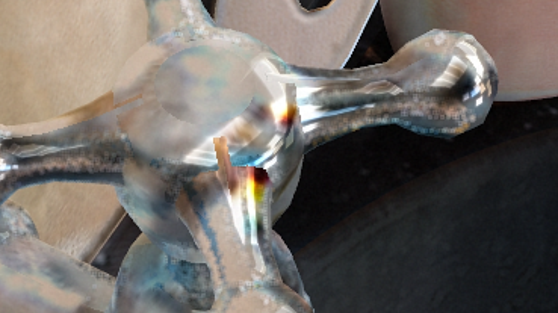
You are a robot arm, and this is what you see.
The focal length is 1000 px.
<question>Distance of the surface at (x=43, y=112) from the lens?
A: 14.6 cm
B: 21.4 cm</question>
<answer>B</answer>
<question>dist the surface at (x=43, y=112) to the silver tap handle at (x=173, y=108)?
A: 1.8 cm
B: 7.2 cm
C: 3.6 cm
D: 14.4 cm</question>
<answer>D</answer>
<question>Quick one: depth of the silver tap handle at (x=173, y=108)?
A: 7.7 cm
B: 70.7 cm
C: 16.1 cm
D: 33.8 cm</question>
<answer>A</answer>
<question>Camera distance of the surface at (x=437, y=82)?
A: 12.1 cm
B: 8.2 cm
C: 26.1 cm
D: 17.8 cm</question>
<answer>B</answer>
<question>Camera-to-surface at (x=109, y=227) range?
A: 12.7 cm
B: 114.9 cm
C: 55.1 cm
D: 26.4 cm</question>
<answer>D</answer>
<question>Find the depth of the surface at (x=65, y=53).
A: 12.3 cm
B: 7.1 cm
C: 21.5 cm</question>
<answer>C</answer>
<question>Would you say the surface at (x=86, y=23) lies more than 40 cm from where the camera is?
A: No
B: Yes</question>
<answer>A</answer>
<question>Estimate the camera's range to the surface at (x=64, y=70).
A: 10.2 cm
B: 97.7 cm
C: 21.6 cm
D: 46.0 cm</question>
<answer>C</answer>
